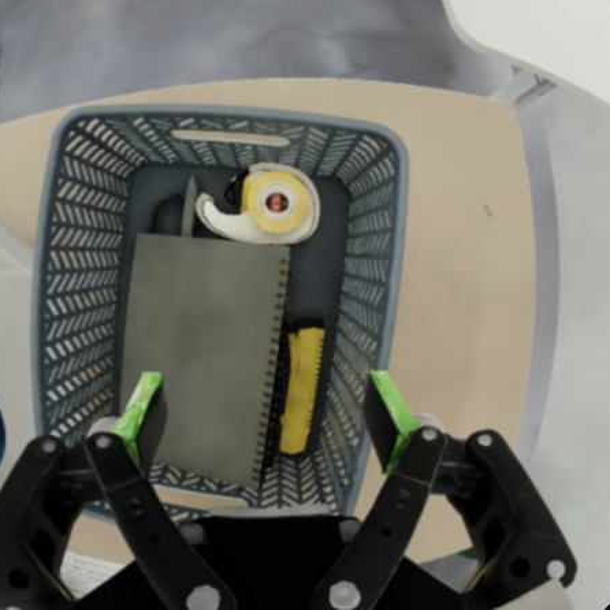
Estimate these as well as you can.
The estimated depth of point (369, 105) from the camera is 30 centimetres.
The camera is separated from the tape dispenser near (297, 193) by 26 centimetres.
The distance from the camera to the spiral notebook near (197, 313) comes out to 27 centimetres.
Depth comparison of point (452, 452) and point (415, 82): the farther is point (415, 82).
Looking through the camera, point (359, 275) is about 26 centimetres away.
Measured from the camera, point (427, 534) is 37 centimetres away.
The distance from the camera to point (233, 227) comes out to 27 centimetres.
